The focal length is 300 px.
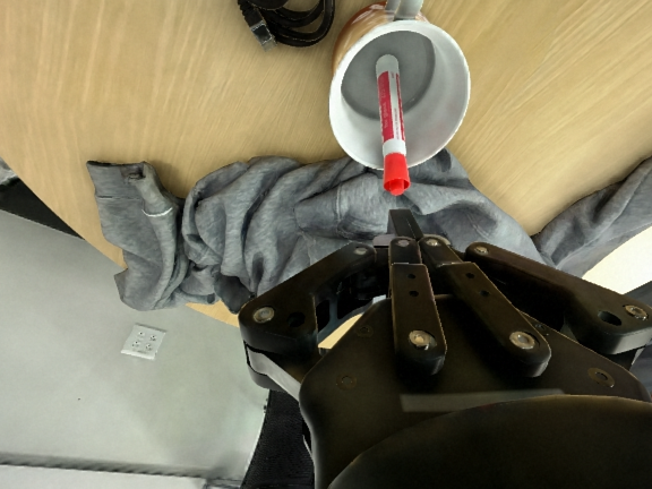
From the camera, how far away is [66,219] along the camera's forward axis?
403mm

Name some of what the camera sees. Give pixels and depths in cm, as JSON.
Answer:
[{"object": "black coiled cable", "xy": [264, 31], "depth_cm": 22.8}]

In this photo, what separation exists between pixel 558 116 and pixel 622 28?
73 millimetres

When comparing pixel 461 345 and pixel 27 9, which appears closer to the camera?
pixel 461 345

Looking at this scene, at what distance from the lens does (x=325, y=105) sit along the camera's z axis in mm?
284

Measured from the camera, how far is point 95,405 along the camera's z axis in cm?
108.0

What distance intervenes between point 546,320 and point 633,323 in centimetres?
3.0

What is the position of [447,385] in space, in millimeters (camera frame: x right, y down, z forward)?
(29, 33, 67)

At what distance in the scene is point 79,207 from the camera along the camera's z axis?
38.9cm

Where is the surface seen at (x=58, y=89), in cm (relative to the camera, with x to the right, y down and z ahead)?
(-23.9, -14.0, 29.0)

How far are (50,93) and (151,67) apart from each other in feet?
0.337

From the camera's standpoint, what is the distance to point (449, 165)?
0.272 m

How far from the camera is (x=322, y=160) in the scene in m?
0.325

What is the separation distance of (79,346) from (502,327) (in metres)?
1.458

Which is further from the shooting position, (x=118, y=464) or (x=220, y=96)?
(x=118, y=464)

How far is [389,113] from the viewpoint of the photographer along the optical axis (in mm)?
219

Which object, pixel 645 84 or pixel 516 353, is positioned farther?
pixel 645 84

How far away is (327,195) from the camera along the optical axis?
0.943ft
